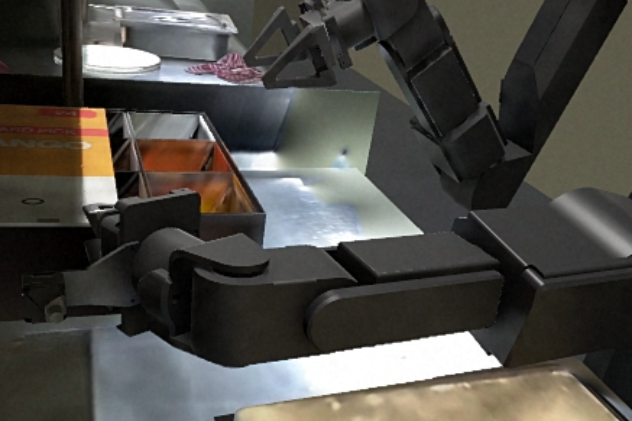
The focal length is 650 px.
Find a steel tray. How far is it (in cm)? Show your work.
Position in the image: (200, 44)
Edges: (121, 38), (228, 49)
Apparent size = sqrt((228 - 121)^2 + (49 - 38)^2) = 108 px
Actual size ≈ 27.1 cm
Depth = focal length * actual size / apparent size = 650 * 27.1 / 108 = 163.1 cm
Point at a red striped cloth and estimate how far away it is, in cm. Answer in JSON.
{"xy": [237, 67], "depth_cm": 161.5}
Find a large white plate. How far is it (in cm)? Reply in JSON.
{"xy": [133, 62], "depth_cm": 148.5}
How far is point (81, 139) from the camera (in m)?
0.720
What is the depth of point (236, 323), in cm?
40.1
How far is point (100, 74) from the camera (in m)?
1.363
